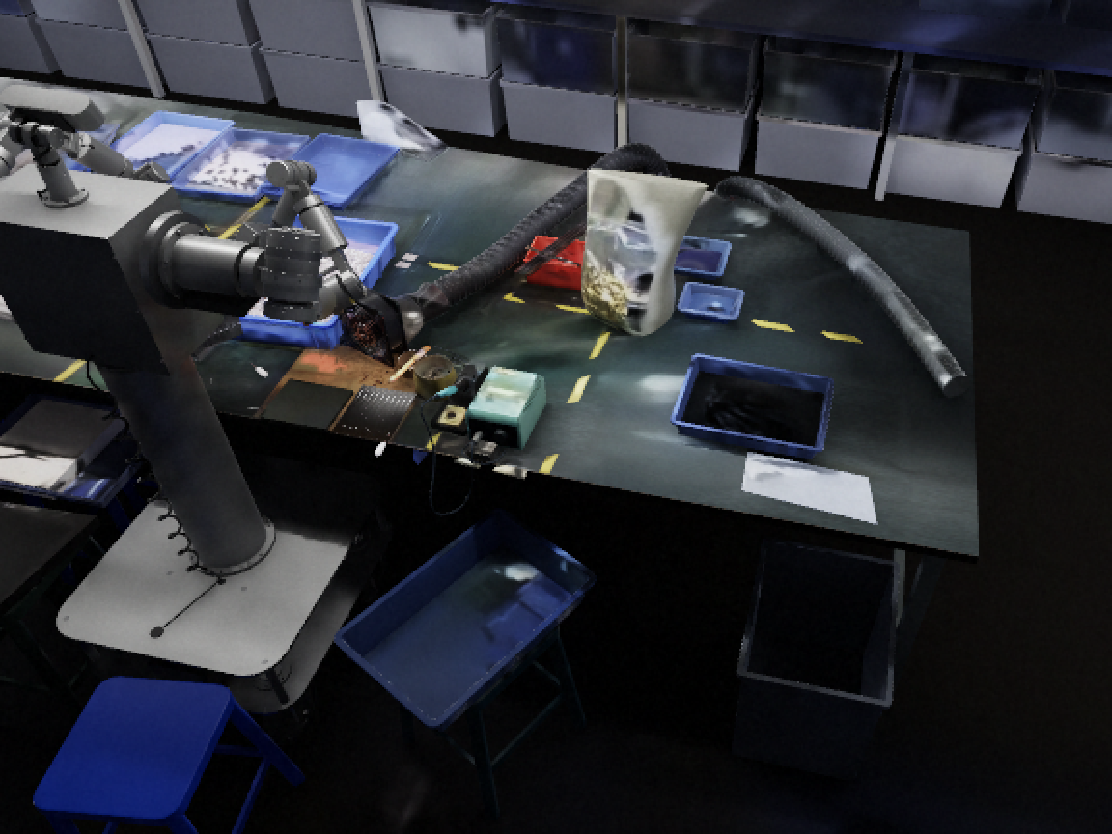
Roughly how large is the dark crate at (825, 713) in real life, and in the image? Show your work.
Physical size ≈ 54.2 cm
Opposite edges: (798, 768), (840, 550)
Apparent size = √((840 - 798)² + (768 - 550)²) = 222 px
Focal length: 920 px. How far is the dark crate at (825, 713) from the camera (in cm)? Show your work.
Depth = focal length · physical size / apparent size = 920 · 54.2 / 222 = 224.6 cm
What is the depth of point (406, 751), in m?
2.267
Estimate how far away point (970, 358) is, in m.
2.300
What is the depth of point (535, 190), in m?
2.801
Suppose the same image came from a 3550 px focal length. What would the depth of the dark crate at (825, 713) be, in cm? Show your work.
Depth = focal length · physical size / apparent size = 3550 · 54.2 / 222 = 866.7 cm
